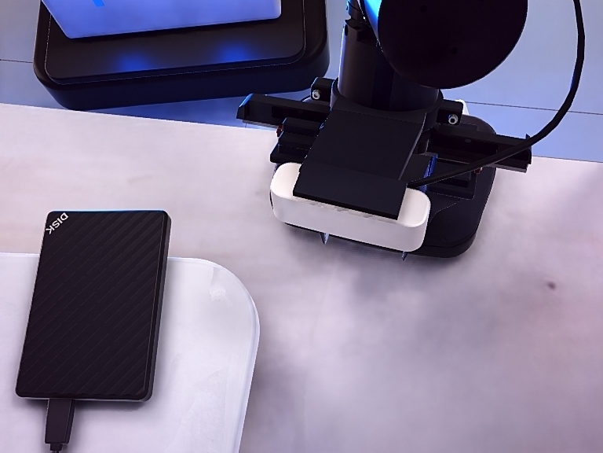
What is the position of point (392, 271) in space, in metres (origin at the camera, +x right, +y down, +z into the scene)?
(0.063, 0.031, 0.482)

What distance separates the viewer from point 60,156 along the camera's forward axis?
0.55m

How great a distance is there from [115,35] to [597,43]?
0.94 metres

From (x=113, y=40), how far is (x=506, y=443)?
1.11m

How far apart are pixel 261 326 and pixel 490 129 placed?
208mm

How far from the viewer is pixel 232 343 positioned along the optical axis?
41.6 cm

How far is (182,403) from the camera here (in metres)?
0.41

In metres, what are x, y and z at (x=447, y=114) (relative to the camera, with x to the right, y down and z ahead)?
(0.081, -0.062, 0.385)

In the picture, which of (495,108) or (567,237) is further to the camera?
(495,108)

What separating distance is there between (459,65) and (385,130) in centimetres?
7.2

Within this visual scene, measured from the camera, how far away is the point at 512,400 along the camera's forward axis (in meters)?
0.44

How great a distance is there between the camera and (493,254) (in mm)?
478

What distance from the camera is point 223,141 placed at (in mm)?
536

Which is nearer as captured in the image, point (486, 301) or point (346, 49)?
point (346, 49)

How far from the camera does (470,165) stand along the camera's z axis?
0.35 metres

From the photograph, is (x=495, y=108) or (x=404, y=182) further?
(x=495, y=108)

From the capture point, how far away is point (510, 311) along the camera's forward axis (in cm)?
46.2
